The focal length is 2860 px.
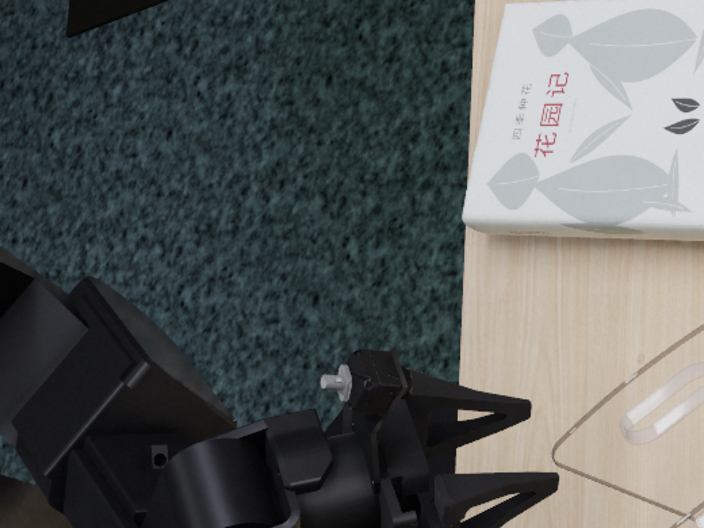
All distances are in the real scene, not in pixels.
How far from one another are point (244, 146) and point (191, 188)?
8.5cm

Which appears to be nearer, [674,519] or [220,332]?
[674,519]

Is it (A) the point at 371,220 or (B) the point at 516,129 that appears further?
(A) the point at 371,220

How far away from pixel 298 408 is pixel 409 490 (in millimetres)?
1372

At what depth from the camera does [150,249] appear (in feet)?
10.32

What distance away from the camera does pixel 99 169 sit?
10.671 feet

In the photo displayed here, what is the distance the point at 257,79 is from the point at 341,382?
164.0 centimetres

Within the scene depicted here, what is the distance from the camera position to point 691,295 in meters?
1.73

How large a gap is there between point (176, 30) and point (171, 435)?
1580 millimetres

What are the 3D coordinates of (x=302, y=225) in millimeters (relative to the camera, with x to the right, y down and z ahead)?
(-51, -40, 2982)

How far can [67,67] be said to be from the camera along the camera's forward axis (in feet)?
11.00

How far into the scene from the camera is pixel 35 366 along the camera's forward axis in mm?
1770

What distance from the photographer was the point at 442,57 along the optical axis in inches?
114.46

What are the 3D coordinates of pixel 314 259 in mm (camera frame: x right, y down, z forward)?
(-38, -5, 2954)

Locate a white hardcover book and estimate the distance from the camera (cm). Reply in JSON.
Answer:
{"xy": [576, 132], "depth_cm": 178.5}

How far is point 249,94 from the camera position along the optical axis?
3.10 m

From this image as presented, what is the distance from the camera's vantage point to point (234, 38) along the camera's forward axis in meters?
3.15

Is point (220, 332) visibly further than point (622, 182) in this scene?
Yes
